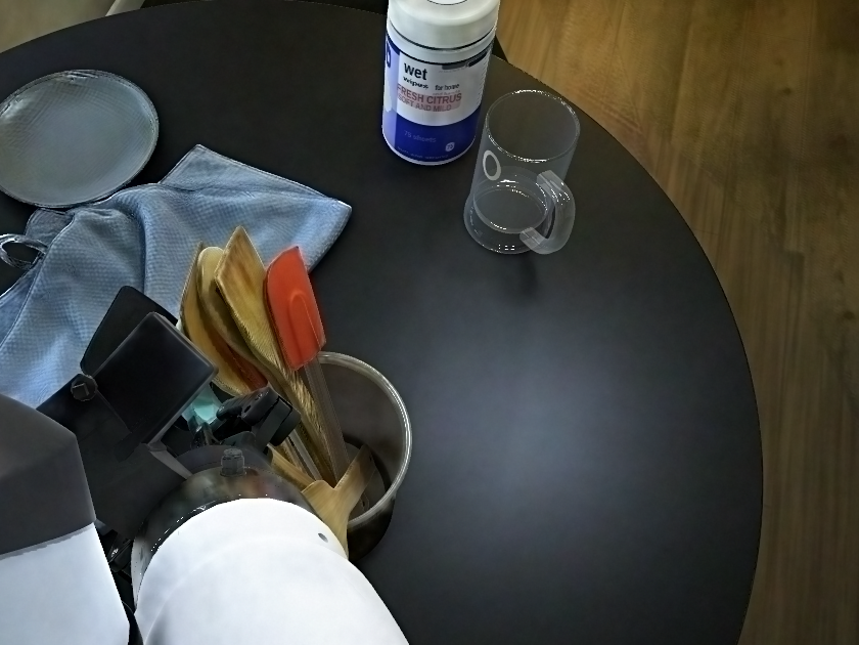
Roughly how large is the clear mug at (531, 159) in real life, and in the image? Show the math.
Physical size ≈ 16.9 cm
Edge pixels: (510, 253), (547, 92)
Size in pixels = √((547 − 510)² + (253 − 92)²) = 165 px
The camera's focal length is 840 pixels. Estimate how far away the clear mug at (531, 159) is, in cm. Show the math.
Depth = focal length × physical size / size in pixels = 840 × 16.9 / 165 = 86.0 cm
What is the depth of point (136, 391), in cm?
36.1
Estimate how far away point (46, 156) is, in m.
0.96
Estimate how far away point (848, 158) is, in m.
1.89
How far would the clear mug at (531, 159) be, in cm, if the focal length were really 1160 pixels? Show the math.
Depth = focal length × physical size / size in pixels = 1160 × 16.9 / 165 = 118.8 cm
